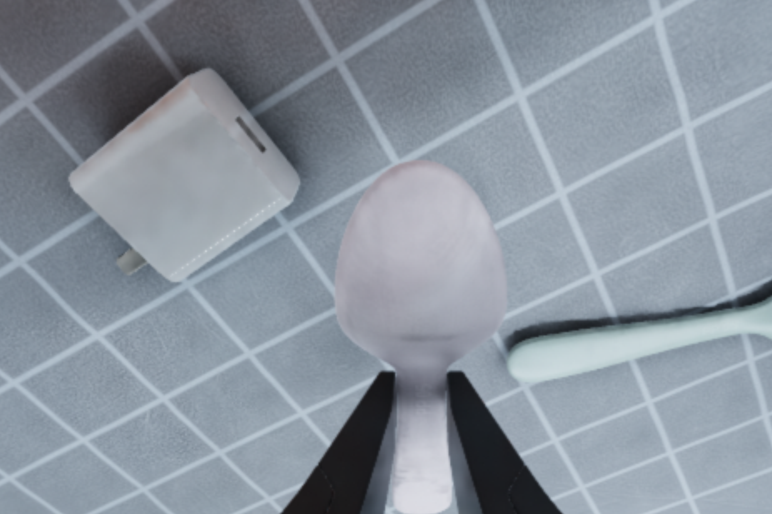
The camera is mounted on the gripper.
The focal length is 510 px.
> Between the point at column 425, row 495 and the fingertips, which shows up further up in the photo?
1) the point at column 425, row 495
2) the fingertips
2
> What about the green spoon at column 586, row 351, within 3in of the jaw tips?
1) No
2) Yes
1
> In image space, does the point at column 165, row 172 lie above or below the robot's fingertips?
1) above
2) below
1
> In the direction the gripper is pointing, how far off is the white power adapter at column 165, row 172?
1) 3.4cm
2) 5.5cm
2
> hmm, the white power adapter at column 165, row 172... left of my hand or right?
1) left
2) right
1
